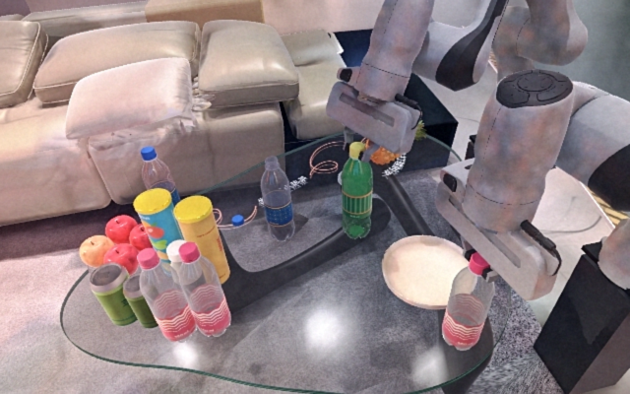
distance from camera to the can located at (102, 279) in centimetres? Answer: Maybe 73.0 centimetres.
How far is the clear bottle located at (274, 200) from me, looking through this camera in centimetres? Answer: Close to 86.0 centimetres.
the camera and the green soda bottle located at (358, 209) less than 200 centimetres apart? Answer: yes
